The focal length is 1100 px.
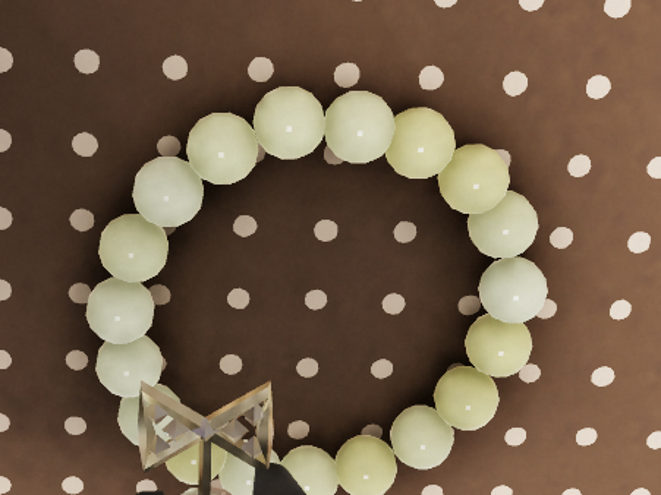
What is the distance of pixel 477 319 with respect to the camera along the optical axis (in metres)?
0.17

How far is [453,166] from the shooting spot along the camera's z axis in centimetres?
15.7

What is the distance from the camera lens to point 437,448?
17.4cm

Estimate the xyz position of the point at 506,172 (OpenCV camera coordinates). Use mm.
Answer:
(25, -11, 158)

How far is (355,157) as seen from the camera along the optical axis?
15.3 centimetres

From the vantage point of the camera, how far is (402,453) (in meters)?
0.18

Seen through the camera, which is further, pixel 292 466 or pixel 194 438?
pixel 292 466

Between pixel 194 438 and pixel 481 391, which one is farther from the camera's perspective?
pixel 481 391

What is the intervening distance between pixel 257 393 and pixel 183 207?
0.05 meters

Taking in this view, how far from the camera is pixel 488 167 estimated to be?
0.512 ft

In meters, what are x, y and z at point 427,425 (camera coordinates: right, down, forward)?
(0.015, 0.028, 0.175)

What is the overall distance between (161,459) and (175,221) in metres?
0.05

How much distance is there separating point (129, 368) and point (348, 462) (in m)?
0.04

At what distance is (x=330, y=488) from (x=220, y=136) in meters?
0.06

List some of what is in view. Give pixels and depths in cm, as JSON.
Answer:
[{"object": "light green bead bracelet", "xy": [160, 183], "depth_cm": 15.2}]

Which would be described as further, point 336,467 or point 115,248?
point 336,467

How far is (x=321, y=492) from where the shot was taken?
0.576ft

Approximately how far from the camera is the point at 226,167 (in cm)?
15.1
